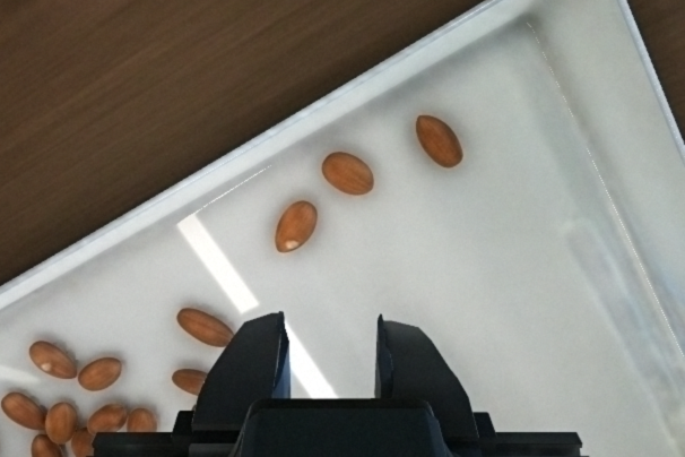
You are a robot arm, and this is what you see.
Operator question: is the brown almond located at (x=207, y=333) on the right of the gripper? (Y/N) N
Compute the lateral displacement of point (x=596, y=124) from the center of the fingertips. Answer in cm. Right 8.3 cm
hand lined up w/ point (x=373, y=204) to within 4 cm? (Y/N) Y
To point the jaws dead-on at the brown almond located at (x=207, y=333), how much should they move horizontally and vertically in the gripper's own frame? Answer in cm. Left 4.5 cm, then down 3.3 cm
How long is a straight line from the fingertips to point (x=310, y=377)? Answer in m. 0.081 m
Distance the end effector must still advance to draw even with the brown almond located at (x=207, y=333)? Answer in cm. 5.4 cm
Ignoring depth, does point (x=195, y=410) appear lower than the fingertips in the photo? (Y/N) Y
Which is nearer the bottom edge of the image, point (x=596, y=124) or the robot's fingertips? The robot's fingertips
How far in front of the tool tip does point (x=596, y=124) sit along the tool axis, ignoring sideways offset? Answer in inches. 1.9 in
